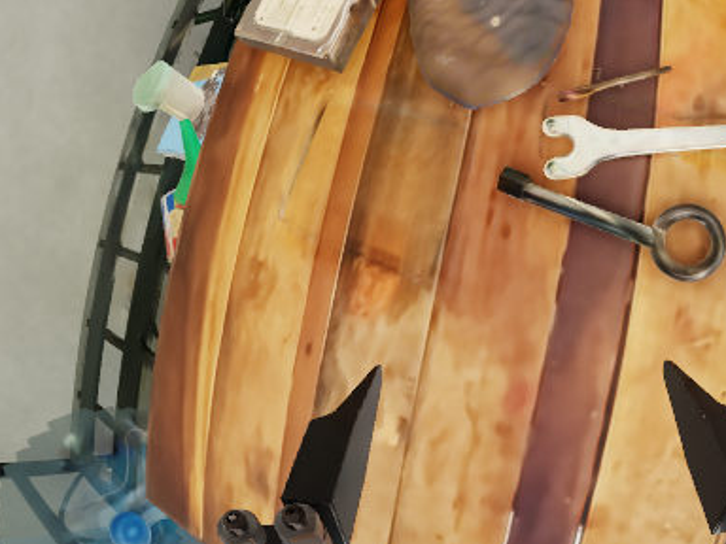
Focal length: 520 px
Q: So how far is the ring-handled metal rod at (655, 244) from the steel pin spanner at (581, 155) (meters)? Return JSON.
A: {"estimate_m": 0.081}
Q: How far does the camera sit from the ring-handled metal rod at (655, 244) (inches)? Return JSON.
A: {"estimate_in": 11.2}
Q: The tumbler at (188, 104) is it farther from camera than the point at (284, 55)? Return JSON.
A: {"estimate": true}
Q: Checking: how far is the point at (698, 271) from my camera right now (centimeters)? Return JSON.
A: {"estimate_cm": 26.8}
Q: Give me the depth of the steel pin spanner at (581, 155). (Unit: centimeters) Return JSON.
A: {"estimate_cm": 32.2}
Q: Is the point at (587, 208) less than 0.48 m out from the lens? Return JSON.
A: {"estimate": true}
